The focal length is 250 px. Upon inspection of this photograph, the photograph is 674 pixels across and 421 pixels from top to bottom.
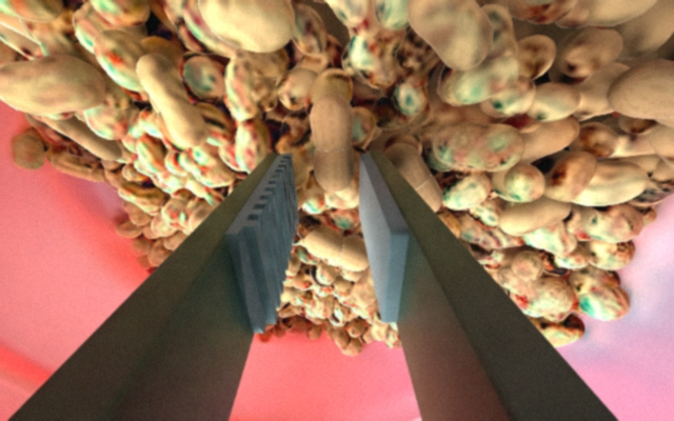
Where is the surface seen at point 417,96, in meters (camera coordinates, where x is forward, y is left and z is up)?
(0.081, -0.026, 0.037)

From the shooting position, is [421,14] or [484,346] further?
[421,14]

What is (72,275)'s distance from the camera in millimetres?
180

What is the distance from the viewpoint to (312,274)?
14.2cm

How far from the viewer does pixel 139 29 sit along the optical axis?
8.3cm

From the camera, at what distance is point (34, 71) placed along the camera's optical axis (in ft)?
0.263

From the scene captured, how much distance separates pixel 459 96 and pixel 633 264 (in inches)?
4.50

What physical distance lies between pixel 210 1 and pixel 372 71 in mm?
46

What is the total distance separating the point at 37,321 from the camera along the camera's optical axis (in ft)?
0.529

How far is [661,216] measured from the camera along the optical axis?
0.096 m

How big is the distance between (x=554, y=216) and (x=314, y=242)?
8.6 cm

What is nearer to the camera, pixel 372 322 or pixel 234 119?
pixel 234 119

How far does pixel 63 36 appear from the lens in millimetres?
83

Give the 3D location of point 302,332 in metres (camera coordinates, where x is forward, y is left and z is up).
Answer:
(0.243, 0.034, -0.120)

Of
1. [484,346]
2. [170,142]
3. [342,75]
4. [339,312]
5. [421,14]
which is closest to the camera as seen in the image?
[484,346]

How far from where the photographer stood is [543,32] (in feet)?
0.246

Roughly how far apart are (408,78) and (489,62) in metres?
0.022
